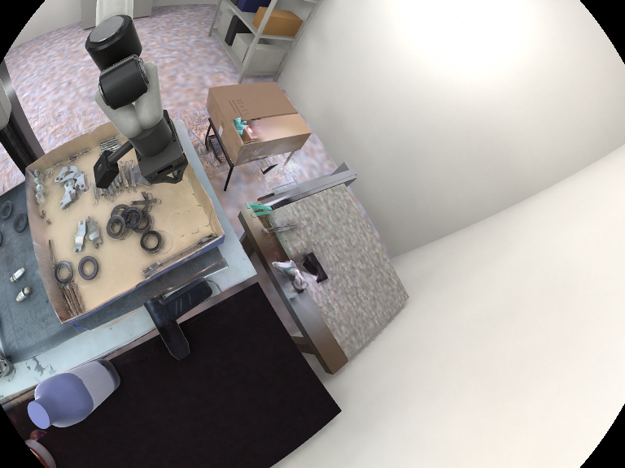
Tell me whether the black angular fixture at column 200, row 288 is closer to the camera than the large carton at column 225, row 104. True or false?
true
In this picture, how far from the camera is pixel column 74, row 187? Roughly is fine. Tell me briefly.
It's 33 centimeters away.
Pixel column 44, row 212 or pixel column 404, row 271, which one's closer? Tell me briefly.
Closer: pixel column 44, row 212
Measure the cardboard parts tray at column 188, row 201 to the large carton at column 225, row 104, straight line. Roughly is fine. Tell me briefly.
About 98 centimeters.
